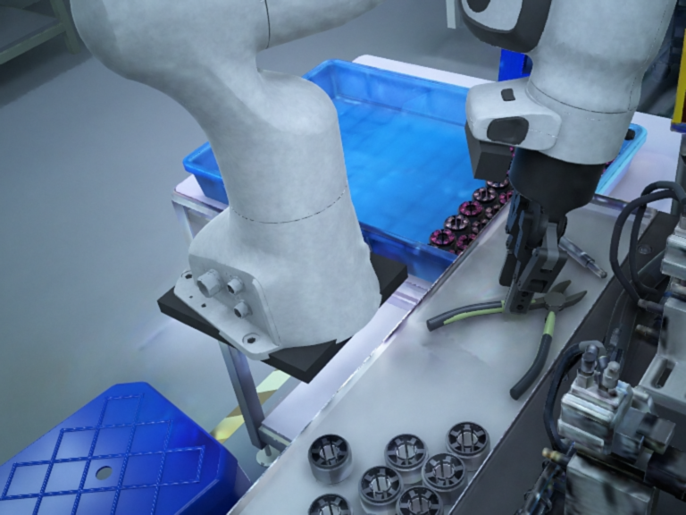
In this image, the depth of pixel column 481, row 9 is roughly 64.5 cm.
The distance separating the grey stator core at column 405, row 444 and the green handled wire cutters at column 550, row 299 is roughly 21.5 cm.
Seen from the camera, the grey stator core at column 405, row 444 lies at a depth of 66.4 cm.
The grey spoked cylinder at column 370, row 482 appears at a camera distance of 62.8 cm.
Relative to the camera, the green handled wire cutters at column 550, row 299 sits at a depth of 77.2 cm.
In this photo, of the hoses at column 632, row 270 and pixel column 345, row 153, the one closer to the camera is the hoses at column 632, row 270.
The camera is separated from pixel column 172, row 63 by 57.9 cm.
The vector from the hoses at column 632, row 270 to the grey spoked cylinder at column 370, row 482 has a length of 28.9 cm.
